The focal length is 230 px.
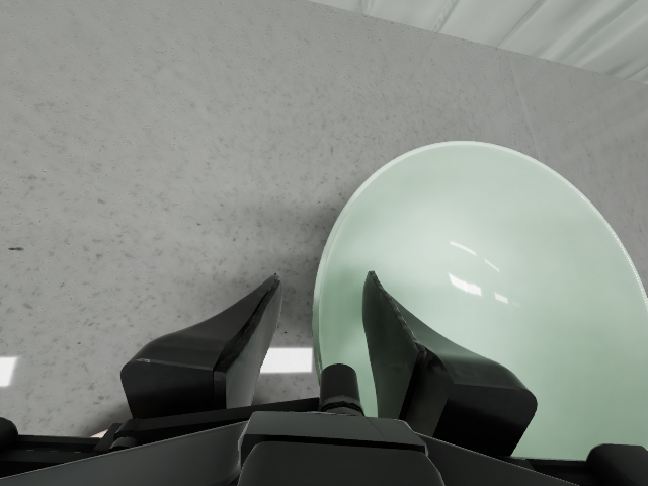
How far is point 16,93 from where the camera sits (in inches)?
7.03

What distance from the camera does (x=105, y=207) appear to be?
0.571 ft

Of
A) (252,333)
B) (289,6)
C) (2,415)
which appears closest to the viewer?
(252,333)

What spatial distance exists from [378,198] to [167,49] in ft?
0.791

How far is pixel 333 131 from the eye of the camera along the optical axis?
22.4 centimetres

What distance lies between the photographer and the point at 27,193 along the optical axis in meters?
0.166

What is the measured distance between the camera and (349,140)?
22.6 cm

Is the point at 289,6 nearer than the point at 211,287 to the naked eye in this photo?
No

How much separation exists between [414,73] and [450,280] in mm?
234

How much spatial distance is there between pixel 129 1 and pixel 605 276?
43.7 cm

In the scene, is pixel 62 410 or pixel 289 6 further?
pixel 289 6

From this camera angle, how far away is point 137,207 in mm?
178

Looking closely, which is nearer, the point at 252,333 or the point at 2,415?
the point at 252,333

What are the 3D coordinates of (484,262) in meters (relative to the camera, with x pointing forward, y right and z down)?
(0.192, 0.135, 0.017)

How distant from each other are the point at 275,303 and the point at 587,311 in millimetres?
198

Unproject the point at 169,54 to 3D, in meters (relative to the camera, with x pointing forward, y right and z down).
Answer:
(0.209, -0.141, -0.173)

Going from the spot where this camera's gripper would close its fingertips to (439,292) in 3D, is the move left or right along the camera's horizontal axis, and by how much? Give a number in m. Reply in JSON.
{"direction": "right", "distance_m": 0.102}

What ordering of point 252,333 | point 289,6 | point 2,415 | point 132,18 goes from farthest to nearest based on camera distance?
point 289,6, point 132,18, point 2,415, point 252,333

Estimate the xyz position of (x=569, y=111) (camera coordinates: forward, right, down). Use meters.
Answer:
(0.294, 0.317, -0.169)

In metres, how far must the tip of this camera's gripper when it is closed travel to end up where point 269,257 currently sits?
0.082

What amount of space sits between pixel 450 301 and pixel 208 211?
0.720ft

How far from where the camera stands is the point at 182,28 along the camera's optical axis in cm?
21.7

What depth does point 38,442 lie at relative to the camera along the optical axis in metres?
0.050

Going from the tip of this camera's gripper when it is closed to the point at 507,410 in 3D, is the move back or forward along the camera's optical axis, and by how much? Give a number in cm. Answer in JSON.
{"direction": "back", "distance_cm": 7.2}

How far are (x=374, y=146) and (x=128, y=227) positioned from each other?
8.81 inches

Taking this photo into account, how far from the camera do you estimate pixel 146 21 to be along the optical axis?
21.2 centimetres

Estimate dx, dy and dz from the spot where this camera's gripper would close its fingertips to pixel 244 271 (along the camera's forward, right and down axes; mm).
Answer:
(61, -64, -3)
